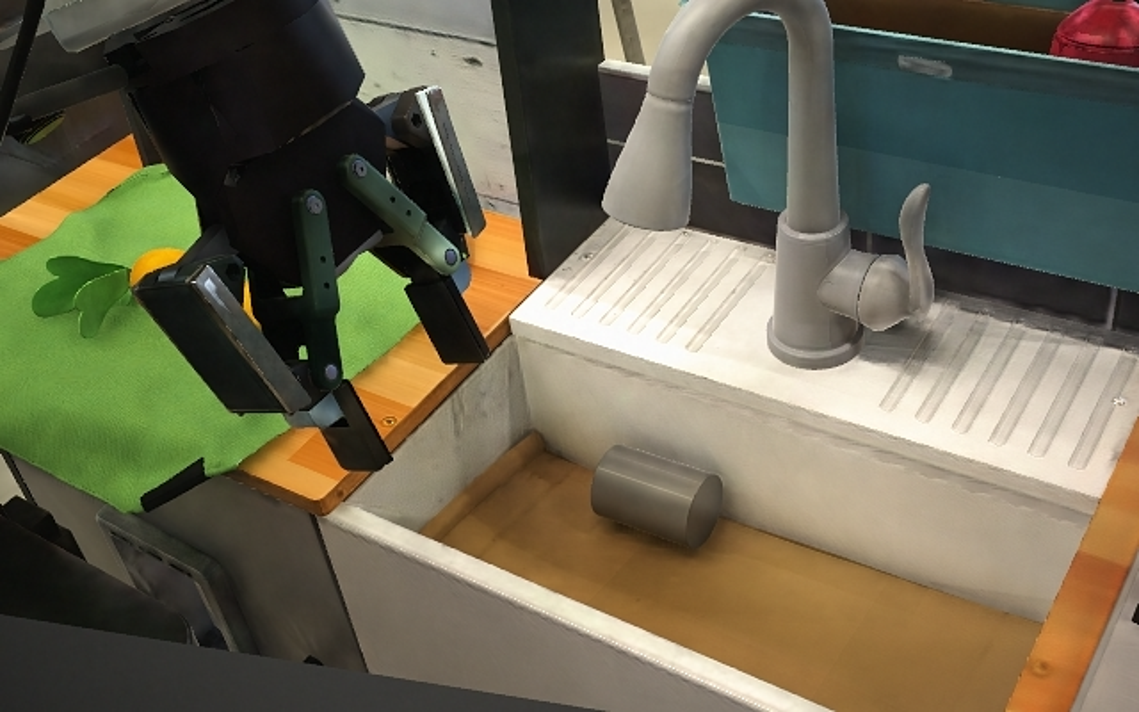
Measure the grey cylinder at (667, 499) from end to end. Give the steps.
Actual size ≈ 7.2 cm
Edge pixels: (594, 475), (718, 516)
Apparent size = √((718 - 594)² + (516 - 475)²) = 131 px
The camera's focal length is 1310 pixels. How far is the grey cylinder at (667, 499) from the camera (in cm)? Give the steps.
Depth = focal length × actual size / apparent size = 1310 × 7.2 / 131 = 72.0 cm
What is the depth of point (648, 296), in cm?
73.7
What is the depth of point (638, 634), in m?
0.568
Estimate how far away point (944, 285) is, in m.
0.705
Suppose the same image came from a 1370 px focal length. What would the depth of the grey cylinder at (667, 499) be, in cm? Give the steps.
Depth = focal length × actual size / apparent size = 1370 × 7.2 / 131 = 75.3 cm
